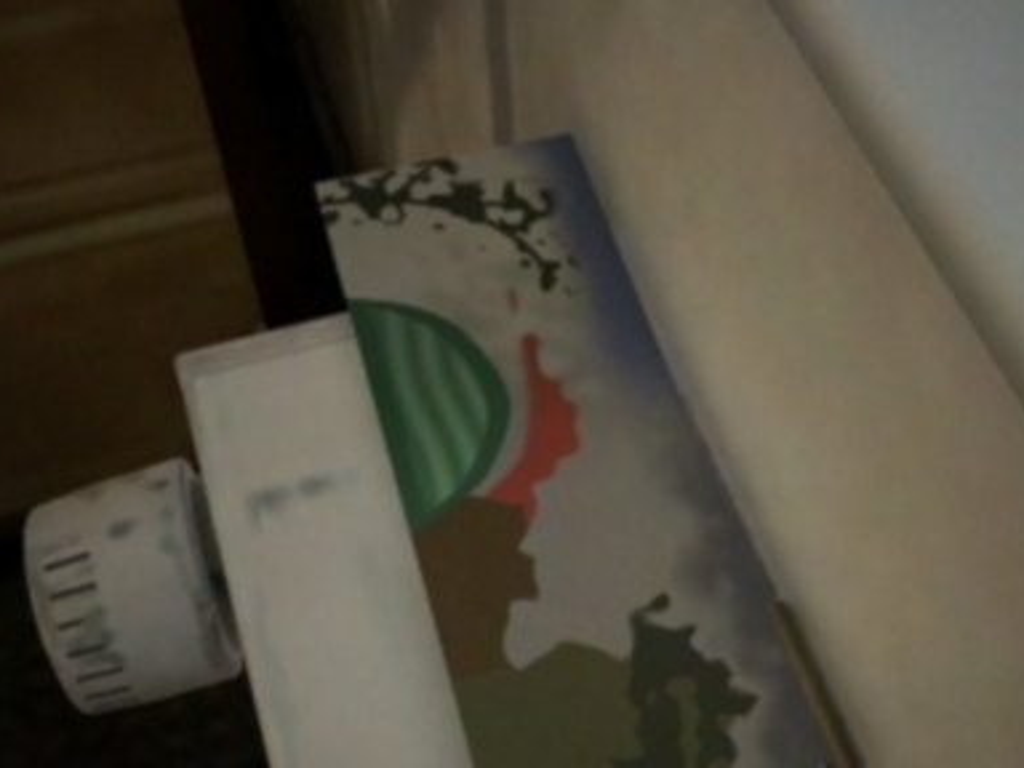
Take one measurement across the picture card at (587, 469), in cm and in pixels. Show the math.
True size ~ 7.7 cm
Edge pixels: (405, 519), (698, 439)
Size in pixels = sqrt((698 - 405)**2 + (519 - 439)**2) = 304 px
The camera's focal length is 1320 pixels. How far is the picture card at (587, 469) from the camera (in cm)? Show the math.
Depth = focal length * true size / size in pixels = 1320 * 7.7 / 304 = 33.4 cm
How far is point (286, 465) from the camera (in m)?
0.33
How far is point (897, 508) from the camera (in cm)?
24.5
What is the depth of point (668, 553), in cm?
32.1
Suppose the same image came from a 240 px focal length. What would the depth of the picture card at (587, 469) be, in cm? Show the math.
Depth = focal length * true size / size in pixels = 240 * 7.7 / 304 = 6.1 cm
